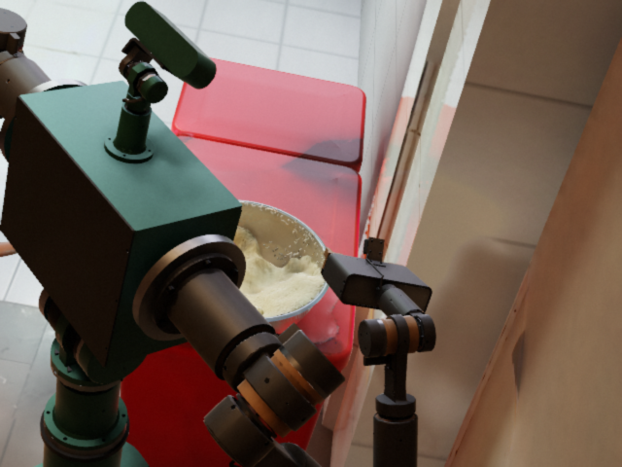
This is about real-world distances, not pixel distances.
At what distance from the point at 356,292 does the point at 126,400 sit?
37.21 inches

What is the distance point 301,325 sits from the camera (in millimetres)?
2353

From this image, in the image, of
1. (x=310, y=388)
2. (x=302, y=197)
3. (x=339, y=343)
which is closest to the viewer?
(x=310, y=388)

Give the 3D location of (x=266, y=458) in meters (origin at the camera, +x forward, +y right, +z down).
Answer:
(1.417, -0.054, 0.276)

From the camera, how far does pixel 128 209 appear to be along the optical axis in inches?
57.78

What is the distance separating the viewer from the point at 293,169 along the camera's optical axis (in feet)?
9.01

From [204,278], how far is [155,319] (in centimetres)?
8.6

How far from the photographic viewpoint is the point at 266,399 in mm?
1367

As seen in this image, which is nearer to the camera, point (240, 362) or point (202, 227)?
point (240, 362)

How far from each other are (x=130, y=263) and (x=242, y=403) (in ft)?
0.78

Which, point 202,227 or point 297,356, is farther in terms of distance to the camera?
point 202,227

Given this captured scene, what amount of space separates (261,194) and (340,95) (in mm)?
497

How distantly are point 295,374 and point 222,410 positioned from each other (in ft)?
0.33

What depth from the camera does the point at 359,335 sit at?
157.7 cm

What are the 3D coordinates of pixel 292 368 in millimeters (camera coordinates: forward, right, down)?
(1377, -23, 160)

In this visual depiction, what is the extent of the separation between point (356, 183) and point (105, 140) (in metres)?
1.25

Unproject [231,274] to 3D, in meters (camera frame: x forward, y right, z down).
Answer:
(1.525, -0.104, 0.054)

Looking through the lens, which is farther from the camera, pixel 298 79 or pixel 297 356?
pixel 298 79

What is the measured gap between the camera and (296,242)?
241.9 centimetres

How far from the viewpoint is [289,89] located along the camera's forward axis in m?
3.00

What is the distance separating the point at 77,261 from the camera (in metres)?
1.57

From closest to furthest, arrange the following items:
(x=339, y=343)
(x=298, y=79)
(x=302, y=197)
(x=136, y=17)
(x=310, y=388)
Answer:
(x=310, y=388), (x=136, y=17), (x=339, y=343), (x=302, y=197), (x=298, y=79)

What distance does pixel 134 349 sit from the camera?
5.217 ft
